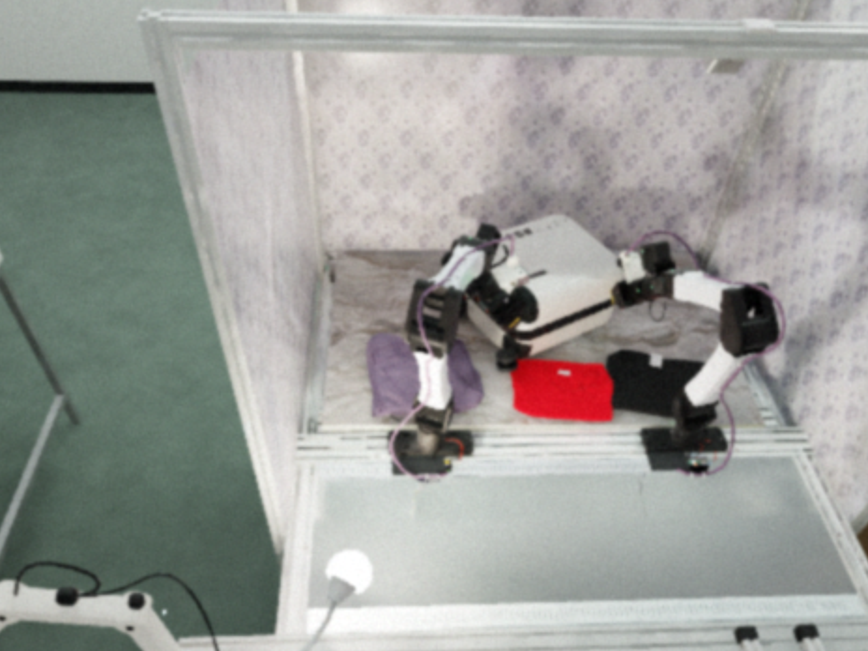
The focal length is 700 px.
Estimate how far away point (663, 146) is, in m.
1.955
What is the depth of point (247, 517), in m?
2.433
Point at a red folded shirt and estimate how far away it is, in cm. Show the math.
Position in the image: (530, 380)
Edges: (512, 386), (611, 393)
Apparent size = sqrt((611 - 512)^2 + (393 - 386)^2) = 99 px
Physical size ≈ 24.9 cm
Depth = focal length * physical size / apparent size = 700 * 24.9 / 99 = 176.1 cm
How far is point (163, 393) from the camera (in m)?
2.800
